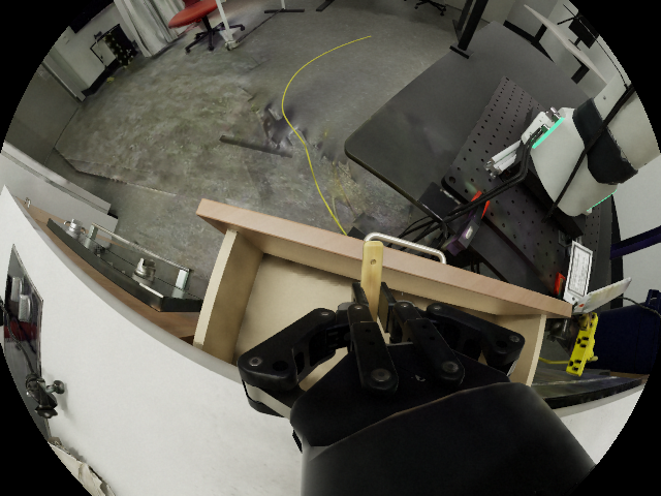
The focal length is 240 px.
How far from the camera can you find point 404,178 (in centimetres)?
30.3

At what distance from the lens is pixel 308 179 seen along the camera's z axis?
1.152 m

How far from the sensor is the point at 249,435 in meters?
0.129

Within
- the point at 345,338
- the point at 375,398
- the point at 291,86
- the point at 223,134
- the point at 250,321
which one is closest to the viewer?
the point at 375,398

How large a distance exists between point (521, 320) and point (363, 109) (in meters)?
1.406

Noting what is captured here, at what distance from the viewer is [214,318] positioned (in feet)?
0.713

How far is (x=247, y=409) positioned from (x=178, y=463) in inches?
4.36

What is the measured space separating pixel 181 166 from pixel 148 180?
281 millimetres

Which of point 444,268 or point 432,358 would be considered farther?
point 444,268

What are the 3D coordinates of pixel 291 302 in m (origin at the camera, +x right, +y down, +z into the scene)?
(-0.052, 0.073, 0.309)

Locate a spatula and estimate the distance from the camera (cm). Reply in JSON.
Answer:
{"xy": [372, 250], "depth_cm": 14.7}

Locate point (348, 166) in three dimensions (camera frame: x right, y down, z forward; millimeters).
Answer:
(93, -417, 1168)

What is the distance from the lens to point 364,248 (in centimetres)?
14.8

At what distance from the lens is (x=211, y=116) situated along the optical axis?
128.6 cm

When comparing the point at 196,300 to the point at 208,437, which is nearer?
the point at 208,437

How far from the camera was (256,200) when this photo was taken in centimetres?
112.6

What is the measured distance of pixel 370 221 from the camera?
1.097 meters

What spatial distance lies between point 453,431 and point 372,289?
12.8 centimetres
